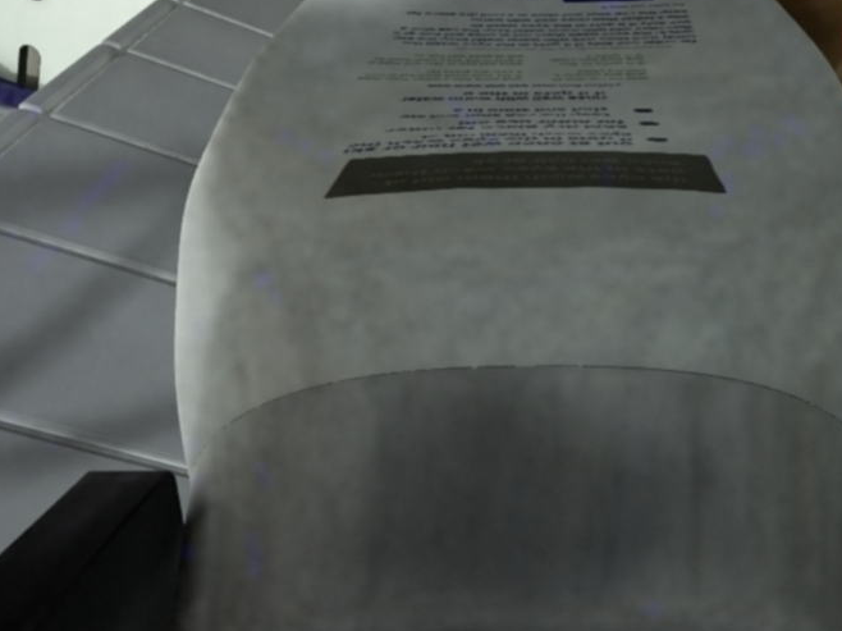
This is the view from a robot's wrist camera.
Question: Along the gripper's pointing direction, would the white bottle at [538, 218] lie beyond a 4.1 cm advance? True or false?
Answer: false

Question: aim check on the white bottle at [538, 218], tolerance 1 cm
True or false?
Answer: false

